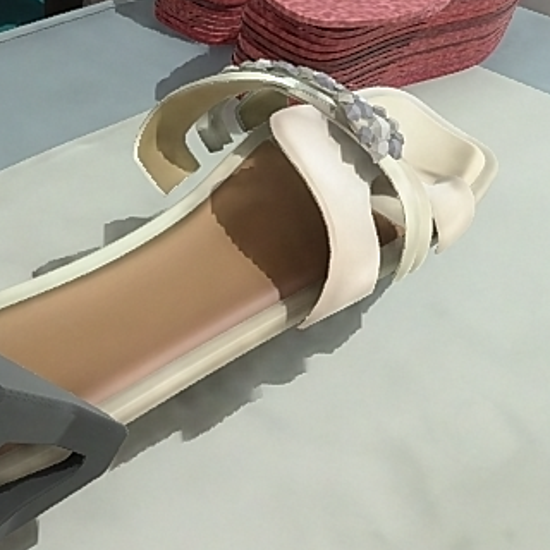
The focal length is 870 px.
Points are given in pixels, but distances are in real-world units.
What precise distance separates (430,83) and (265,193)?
263 mm

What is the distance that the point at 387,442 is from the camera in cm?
28.9

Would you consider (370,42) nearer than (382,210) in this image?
No

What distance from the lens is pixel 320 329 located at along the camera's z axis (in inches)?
12.94

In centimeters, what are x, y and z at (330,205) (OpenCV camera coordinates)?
(1.5, -1.9, 23.8)

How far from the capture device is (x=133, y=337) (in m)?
0.229

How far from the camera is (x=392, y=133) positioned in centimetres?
27.2

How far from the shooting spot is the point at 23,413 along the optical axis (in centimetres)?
15.8

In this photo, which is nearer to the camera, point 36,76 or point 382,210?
point 382,210

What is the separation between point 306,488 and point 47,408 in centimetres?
12.1

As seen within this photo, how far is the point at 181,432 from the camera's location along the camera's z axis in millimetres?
279

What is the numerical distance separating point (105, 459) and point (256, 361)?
4.11 inches

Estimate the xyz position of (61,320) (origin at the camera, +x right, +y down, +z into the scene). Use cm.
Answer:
(-5.7, 1.2, 23.1)

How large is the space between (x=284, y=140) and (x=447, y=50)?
0.292 meters

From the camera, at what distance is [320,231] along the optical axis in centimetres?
26.9

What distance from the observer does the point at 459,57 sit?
0.521m

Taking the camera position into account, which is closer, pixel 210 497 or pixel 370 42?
pixel 210 497
